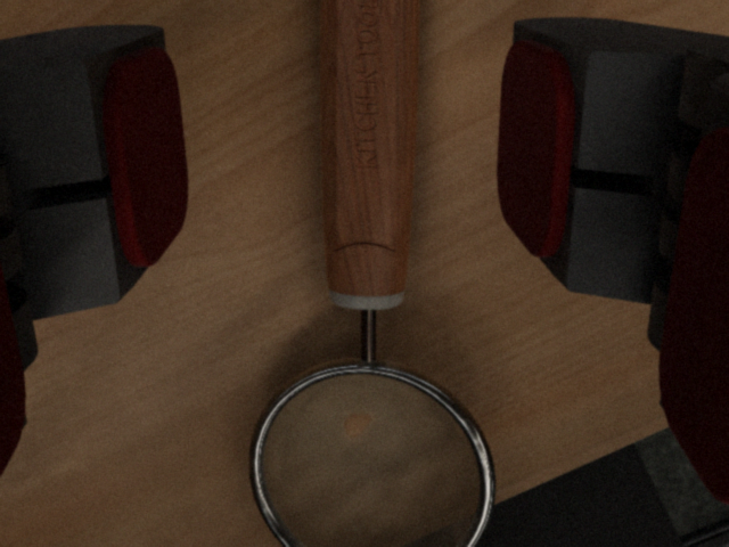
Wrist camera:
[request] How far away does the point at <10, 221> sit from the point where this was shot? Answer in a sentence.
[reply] Judging by eye, the point at <10, 221> is 99 millimeters from the camera.
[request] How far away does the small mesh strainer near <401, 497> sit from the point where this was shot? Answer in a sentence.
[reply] Judging by eye, the small mesh strainer near <401, 497> is 240 millimeters from the camera.
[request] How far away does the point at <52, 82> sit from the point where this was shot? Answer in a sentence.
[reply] Judging by eye, the point at <52, 82> is 100 millimeters from the camera.
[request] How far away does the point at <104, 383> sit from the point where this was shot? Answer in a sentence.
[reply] Judging by eye, the point at <104, 383> is 234 millimeters from the camera.
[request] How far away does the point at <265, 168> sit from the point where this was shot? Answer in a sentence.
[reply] Judging by eye, the point at <265, 168> is 209 millimeters from the camera.
